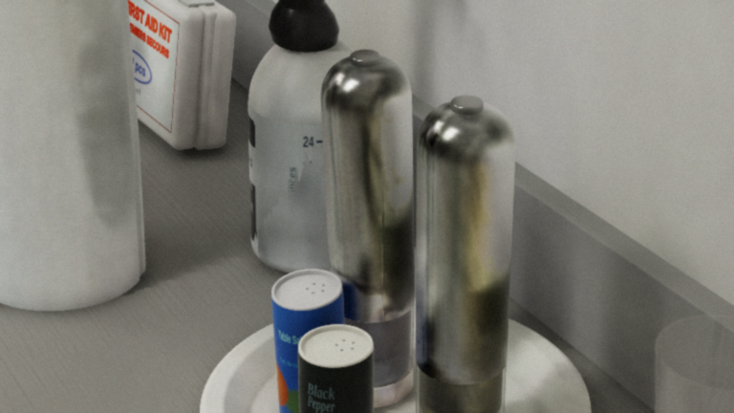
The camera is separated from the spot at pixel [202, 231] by one hundred nine centimetres.
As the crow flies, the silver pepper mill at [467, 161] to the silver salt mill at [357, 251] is twelve centimetres.
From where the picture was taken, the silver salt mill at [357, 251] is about eighty-four centimetres away.
